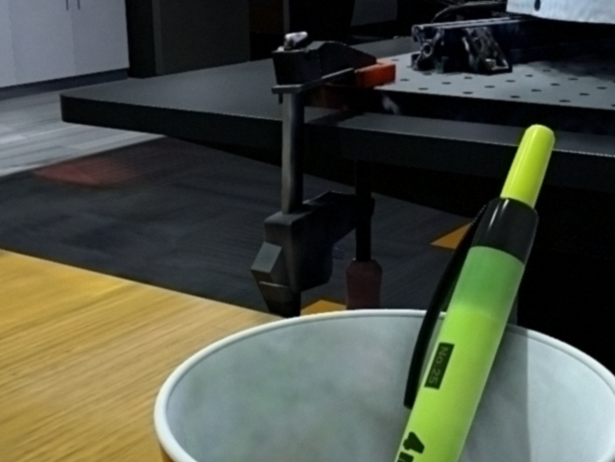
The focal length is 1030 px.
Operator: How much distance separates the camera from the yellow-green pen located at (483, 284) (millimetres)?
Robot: 224
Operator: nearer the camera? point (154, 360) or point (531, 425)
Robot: point (531, 425)
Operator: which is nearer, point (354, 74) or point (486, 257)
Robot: point (486, 257)
